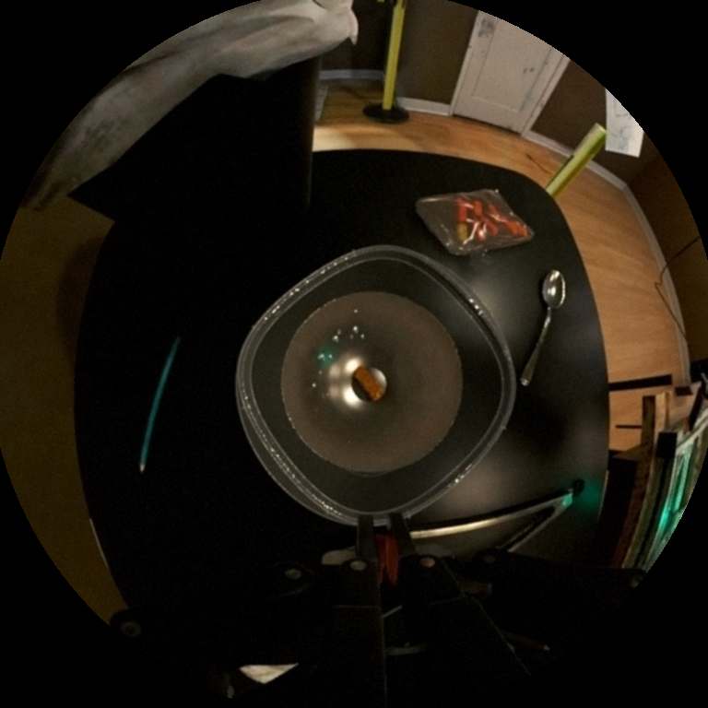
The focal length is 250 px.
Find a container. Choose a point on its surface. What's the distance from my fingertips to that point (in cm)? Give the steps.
Where the fingertips would meet: at (378, 530), depth ≈ 9.8 cm
Container: at (425, 351), depth ≈ 19.7 cm
Ahead = object depth - fingertip depth = 19.7 - 9.8 = 9.9 cm
Right of the fingertips ≈ 4.6 cm
Down from the fingertips ≈ -8.4 cm
Distance = sqrt(ahead^2 + right^2 + down^2) = sqrt(9.9^2 + 4.6^2 + (-8.4)^2) = 13.8 cm
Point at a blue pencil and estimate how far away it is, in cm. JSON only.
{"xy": [150, 421], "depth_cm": 20.8}
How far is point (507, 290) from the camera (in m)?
0.24
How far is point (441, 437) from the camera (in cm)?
15.7
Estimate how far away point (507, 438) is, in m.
0.21
